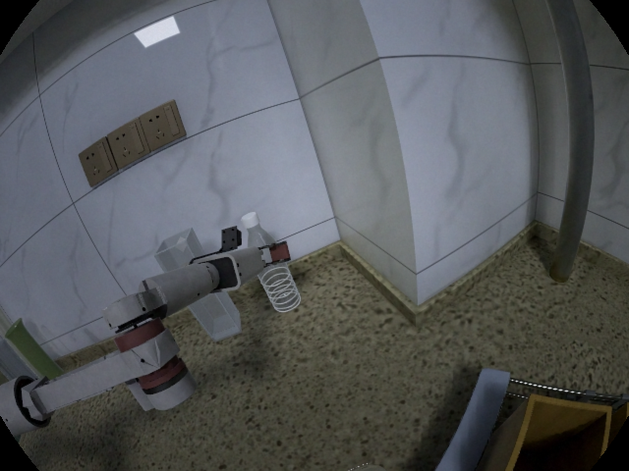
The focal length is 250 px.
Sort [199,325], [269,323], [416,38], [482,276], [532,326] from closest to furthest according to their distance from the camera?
[416,38] → [532,326] → [482,276] → [269,323] → [199,325]

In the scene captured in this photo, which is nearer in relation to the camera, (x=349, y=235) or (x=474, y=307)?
(x=474, y=307)

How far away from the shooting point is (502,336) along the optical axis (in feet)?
0.991

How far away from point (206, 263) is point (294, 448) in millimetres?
282

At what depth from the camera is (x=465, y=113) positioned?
28.4cm

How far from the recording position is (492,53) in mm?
261

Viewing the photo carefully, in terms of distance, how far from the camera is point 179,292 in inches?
7.92

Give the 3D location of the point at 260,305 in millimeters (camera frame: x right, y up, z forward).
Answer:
(-127, -167, 567)

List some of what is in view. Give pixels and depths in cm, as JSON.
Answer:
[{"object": "brown wall sockets", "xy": [99, 153], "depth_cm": 37.6}, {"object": "dish rack", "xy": [494, 392], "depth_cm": 17.9}, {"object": "grey pipe", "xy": [564, 265], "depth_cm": 30.3}]

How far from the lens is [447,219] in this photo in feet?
1.112

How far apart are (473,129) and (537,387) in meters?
0.358

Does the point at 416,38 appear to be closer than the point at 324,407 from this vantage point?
Yes

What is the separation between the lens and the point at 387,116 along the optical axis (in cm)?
26.6

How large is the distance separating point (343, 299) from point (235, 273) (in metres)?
0.295

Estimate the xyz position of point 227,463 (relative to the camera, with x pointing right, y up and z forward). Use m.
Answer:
(-0.128, -0.336, 0.242)

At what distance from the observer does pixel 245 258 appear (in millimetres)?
299

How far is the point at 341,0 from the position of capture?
0.211 m

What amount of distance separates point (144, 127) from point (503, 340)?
0.772 m
